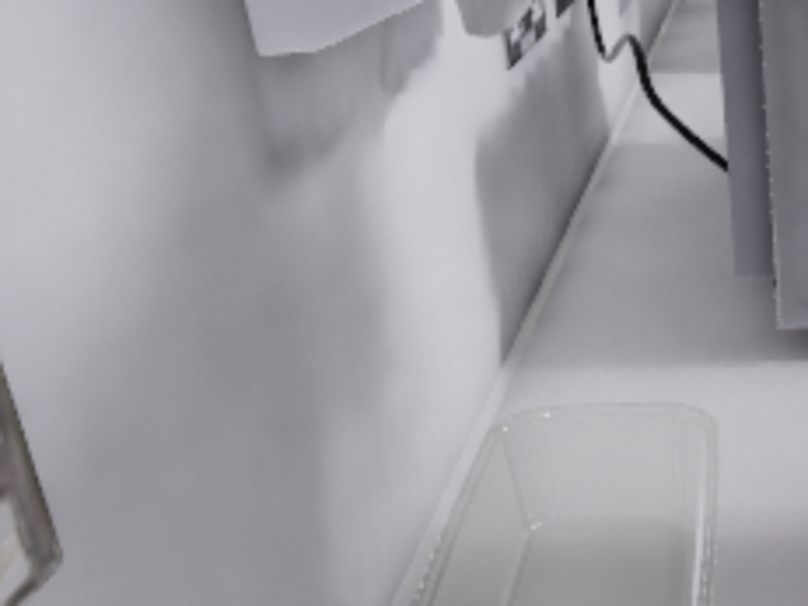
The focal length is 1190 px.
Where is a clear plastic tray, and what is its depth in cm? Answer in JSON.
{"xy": [585, 590], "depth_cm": 52.2}
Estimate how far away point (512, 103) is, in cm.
81.2
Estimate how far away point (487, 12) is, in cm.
47.9
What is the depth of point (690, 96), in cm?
139.3
